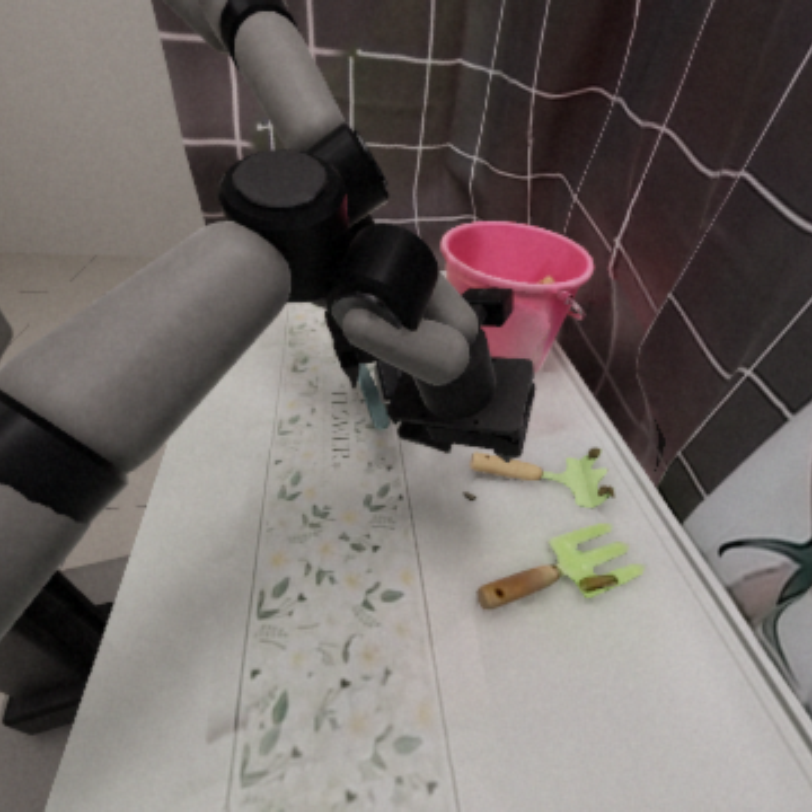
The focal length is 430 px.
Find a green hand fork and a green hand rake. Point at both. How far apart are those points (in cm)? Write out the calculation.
Green hand fork: at (517, 587), depth ≈ 38.6 cm
Green hand rake: at (583, 481), depth ≈ 50.8 cm
Gap in the image plane ≈ 12.9 cm
Depth gap = 50.8 − 38.6 = 12.2 cm
Straight-line distance = √(gap in the image plane² + depth gap²) = √(12.9² + 12.2²) = 17.8 cm
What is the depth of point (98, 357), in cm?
16.0
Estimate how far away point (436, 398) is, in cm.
29.3
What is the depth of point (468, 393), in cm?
28.8
